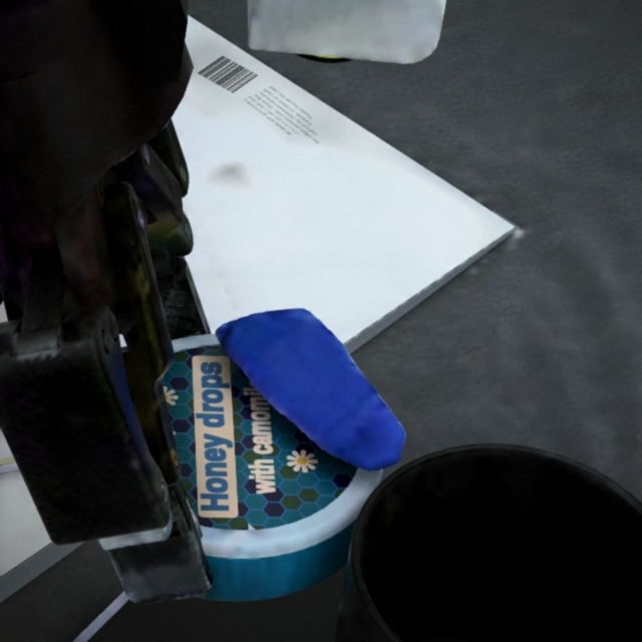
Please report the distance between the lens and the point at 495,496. 63.7 cm
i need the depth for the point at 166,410 57.9 cm
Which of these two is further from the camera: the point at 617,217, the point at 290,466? the point at 617,217
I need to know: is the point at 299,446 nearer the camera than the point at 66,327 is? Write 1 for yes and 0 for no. 0
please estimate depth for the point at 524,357 83.4 cm
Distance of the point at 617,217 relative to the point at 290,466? 30.1 cm
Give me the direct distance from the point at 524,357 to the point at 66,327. 33.0 cm
